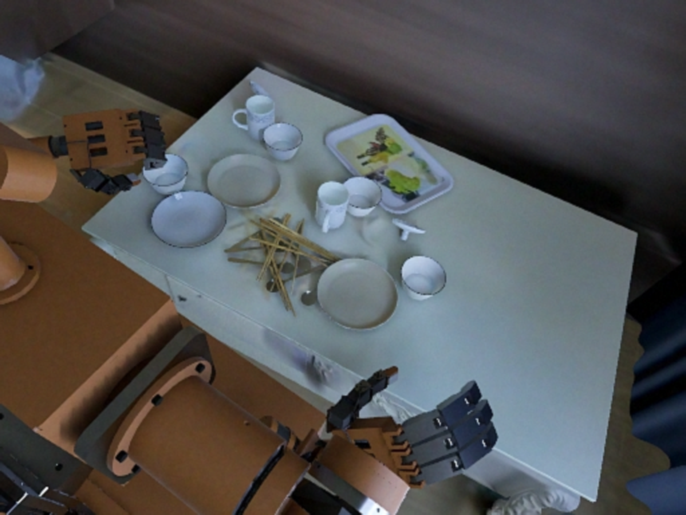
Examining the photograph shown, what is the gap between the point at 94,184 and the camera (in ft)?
3.400

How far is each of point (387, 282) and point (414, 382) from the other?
0.251 meters

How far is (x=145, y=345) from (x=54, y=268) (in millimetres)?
121

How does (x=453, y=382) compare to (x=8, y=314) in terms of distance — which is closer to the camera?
(x=8, y=314)

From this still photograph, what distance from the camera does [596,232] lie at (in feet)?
4.500

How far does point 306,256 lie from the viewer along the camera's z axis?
1204 millimetres

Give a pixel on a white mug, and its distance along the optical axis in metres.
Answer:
(264, 117), 1.339 metres

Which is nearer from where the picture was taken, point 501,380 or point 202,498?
point 202,498

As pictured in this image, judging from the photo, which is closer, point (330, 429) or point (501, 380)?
point (330, 429)

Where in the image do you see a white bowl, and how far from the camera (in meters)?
[290,140], 1.408 meters

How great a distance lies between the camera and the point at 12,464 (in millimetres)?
637

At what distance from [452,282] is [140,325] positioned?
889 millimetres

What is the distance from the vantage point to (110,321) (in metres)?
0.463

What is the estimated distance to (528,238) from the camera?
1.329 m

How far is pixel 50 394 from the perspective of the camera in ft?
1.374

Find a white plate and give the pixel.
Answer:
(204, 217)

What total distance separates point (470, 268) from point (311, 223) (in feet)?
1.426

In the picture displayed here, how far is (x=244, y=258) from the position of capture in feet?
3.872

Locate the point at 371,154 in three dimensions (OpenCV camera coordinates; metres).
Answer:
(0.086, -0.307, 1.431)

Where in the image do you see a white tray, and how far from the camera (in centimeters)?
(371, 156), 142.8 centimeters

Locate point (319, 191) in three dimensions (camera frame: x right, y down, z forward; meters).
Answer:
(-0.059, -0.168, 1.209)
